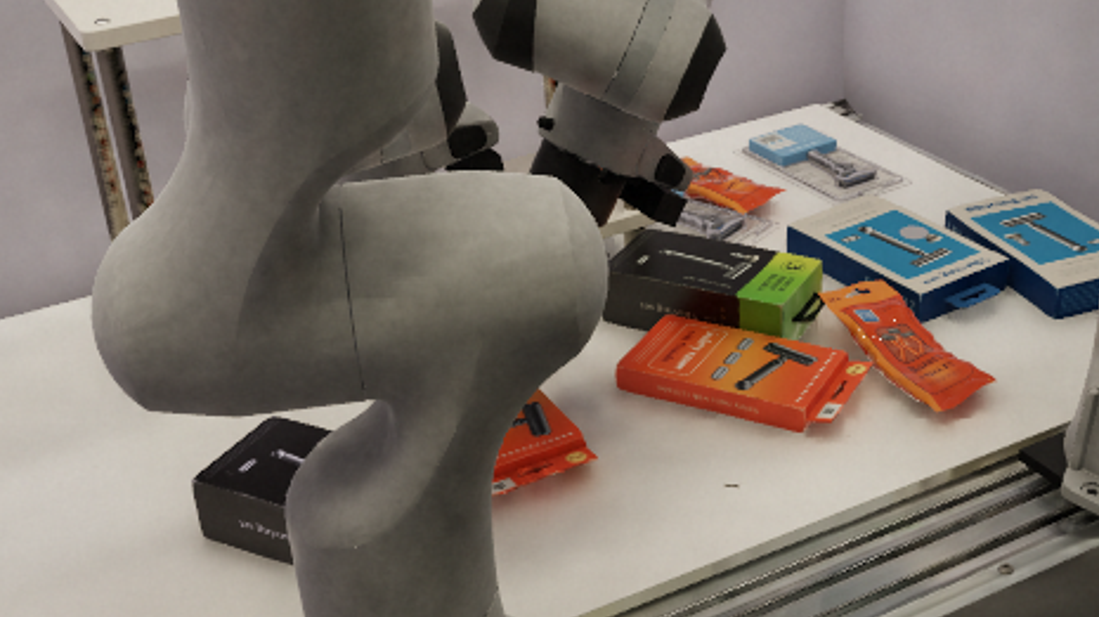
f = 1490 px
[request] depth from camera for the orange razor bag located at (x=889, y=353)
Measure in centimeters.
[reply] 128
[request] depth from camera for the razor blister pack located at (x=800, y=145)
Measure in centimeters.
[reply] 170
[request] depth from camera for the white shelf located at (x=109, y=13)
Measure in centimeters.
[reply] 118
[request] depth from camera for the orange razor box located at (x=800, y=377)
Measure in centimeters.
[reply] 125
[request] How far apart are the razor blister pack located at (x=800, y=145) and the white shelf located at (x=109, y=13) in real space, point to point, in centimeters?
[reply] 82
